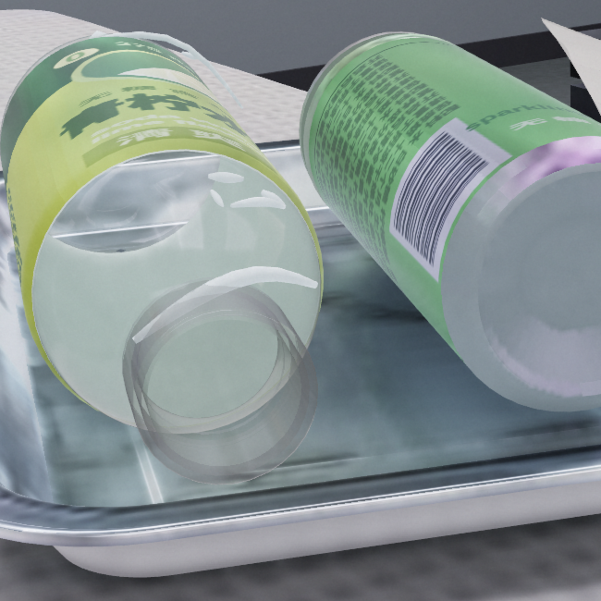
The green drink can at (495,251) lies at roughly 32.1cm from the camera.
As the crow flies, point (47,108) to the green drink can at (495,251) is 12.2cm.
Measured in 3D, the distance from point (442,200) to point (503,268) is 1.9cm.
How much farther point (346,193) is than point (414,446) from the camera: 7.4cm.
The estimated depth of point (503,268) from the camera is 32.4cm.
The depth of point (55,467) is 32.7cm.
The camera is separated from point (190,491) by 31.2cm.
